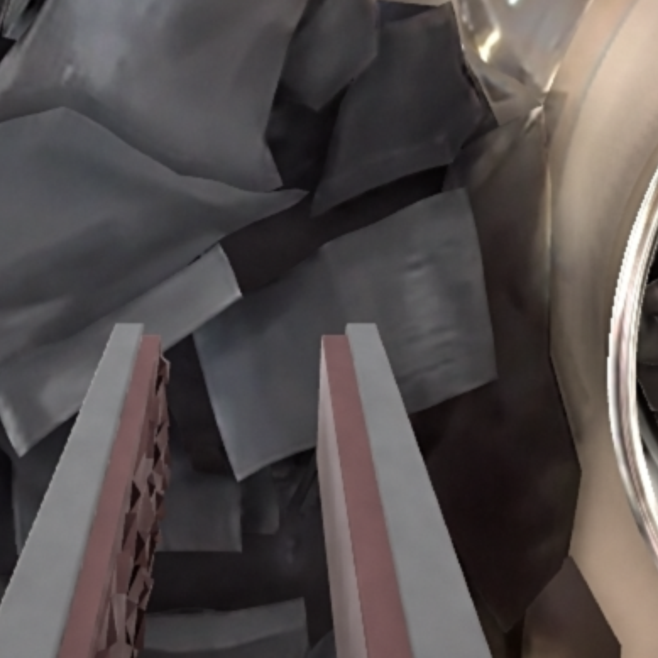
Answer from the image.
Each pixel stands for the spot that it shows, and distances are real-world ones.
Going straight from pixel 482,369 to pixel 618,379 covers 31 mm.
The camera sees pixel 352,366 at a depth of 83 mm.
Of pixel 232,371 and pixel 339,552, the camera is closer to pixel 339,552.
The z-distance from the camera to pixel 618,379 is 180 mm.
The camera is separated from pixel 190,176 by 149 mm.
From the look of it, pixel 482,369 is 177 mm from the camera.
